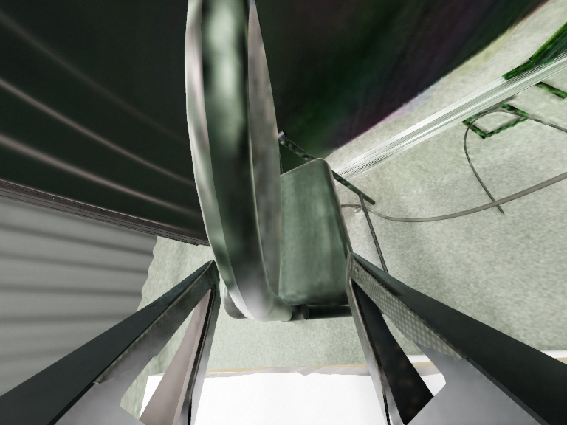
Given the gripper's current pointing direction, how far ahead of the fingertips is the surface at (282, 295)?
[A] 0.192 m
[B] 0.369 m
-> [A]
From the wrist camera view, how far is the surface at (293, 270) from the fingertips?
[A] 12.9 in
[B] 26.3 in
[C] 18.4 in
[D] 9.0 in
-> [A]
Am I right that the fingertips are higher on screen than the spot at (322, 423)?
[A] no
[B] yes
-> [B]
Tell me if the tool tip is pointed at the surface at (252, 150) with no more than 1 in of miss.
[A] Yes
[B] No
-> [B]
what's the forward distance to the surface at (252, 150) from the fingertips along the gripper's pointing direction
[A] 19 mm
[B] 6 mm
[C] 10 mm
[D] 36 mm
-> [D]
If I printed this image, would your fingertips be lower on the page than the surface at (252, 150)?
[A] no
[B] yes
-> [B]
